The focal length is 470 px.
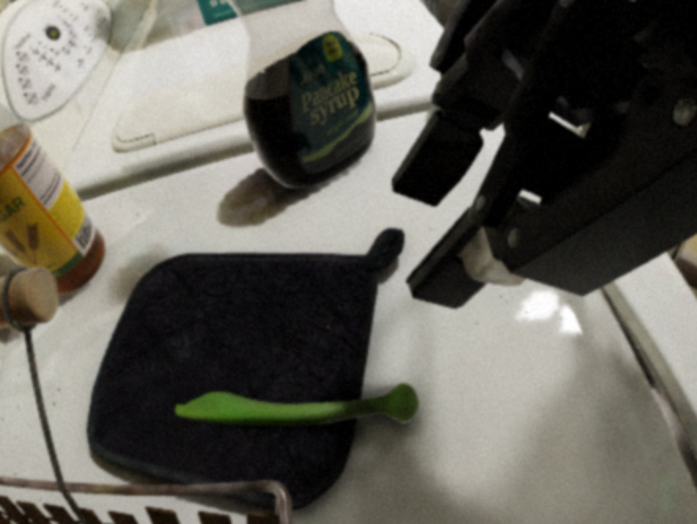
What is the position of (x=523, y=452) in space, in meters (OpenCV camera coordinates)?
(0.087, 0.096, 0.213)

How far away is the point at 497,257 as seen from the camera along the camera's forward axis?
11.6 centimetres

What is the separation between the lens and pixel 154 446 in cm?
22.4

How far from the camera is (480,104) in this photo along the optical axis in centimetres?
16.0

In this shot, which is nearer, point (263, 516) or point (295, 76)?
point (263, 516)

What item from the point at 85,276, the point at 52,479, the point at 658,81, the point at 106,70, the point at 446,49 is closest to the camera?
the point at 658,81

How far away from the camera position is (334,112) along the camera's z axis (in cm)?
31.5

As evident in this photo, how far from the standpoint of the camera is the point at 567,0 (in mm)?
93

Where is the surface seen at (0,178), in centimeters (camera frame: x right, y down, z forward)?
(-21.6, -4.9, 23.3)

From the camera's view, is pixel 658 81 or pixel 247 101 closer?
pixel 658 81

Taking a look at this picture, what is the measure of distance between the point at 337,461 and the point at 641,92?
20.5 centimetres

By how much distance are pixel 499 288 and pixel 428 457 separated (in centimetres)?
11.0

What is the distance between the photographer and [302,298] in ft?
0.875

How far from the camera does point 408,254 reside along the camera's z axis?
0.984 ft

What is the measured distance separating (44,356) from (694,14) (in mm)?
384

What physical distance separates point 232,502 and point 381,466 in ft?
0.260

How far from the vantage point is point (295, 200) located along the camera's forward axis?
1.125 ft
